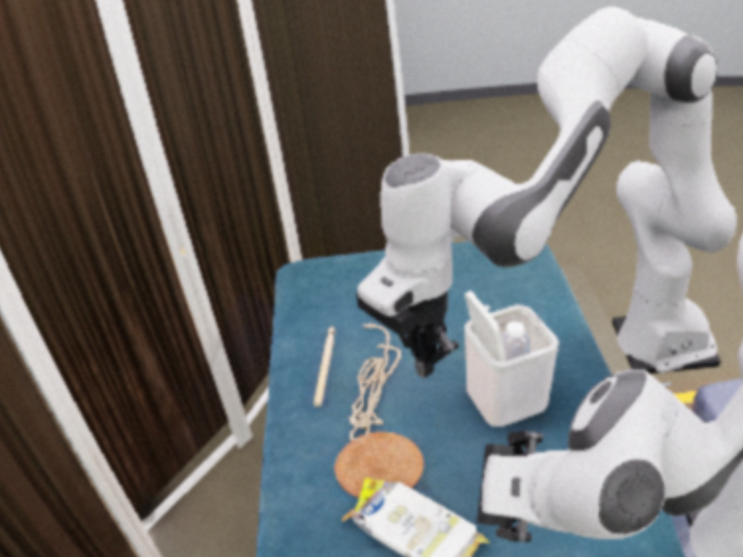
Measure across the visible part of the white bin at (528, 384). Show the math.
True span ≈ 21.5 cm
Edge pixels: (511, 306), (511, 422)
Span in pixels = 422 − 306 = 116 px
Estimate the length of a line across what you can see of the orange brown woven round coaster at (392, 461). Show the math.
True span ≈ 15.9 cm
Edge pixels: (336, 470), (422, 454)
Span in pixels = √((422 − 336)² + (470 − 454)²) = 87 px
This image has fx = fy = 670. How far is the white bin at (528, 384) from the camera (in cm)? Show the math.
Depth = focal length × true span ÷ span in pixels = 670 × 21.5 ÷ 116 = 124.2 cm
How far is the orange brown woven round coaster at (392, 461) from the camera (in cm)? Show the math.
Depth = focal length × true span ÷ span in pixels = 670 × 15.9 ÷ 87 = 122.4 cm
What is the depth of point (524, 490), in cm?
66.8
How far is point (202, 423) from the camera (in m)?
2.05
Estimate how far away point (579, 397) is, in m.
1.22
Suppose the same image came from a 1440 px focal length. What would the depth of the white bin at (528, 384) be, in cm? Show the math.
Depth = focal length × true span ÷ span in pixels = 1440 × 21.5 ÷ 116 = 266.9 cm
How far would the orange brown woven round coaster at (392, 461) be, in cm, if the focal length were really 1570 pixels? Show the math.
Depth = focal length × true span ÷ span in pixels = 1570 × 15.9 ÷ 87 = 286.9 cm
